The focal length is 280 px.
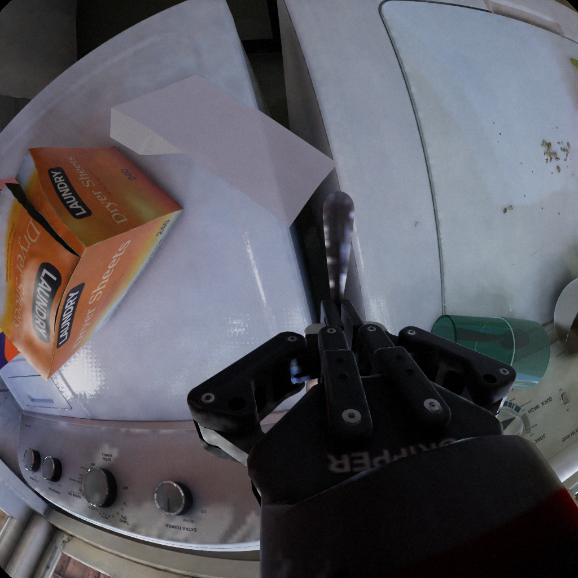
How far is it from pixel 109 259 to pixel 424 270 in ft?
0.948

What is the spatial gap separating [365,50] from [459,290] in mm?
273

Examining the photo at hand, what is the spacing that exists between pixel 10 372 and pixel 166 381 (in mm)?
447

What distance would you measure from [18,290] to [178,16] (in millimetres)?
296

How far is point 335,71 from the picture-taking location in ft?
0.653

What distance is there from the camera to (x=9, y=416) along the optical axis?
1.454 ft

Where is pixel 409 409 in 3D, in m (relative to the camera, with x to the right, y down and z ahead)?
(0.036, 0.036, 0.073)

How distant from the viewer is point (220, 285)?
0.906 feet

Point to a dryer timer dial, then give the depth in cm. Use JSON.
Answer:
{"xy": [105, 495], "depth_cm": 26.2}

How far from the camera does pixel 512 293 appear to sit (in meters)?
0.267

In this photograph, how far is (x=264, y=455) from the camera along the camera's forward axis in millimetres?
63

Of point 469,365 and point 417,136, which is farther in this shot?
point 417,136

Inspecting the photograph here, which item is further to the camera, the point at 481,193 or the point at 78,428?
the point at 78,428

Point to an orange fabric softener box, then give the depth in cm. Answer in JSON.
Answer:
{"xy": [97, 246], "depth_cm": 13.8}

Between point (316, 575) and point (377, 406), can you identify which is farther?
point (377, 406)

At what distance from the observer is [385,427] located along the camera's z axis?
0.233ft

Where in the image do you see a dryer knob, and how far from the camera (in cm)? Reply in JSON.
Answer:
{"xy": [174, 495], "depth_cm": 26.1}

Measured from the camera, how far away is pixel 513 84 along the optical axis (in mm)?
175

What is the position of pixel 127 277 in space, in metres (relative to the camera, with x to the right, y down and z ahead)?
(-0.156, -0.011, 0.237)

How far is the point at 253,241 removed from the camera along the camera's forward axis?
256 mm
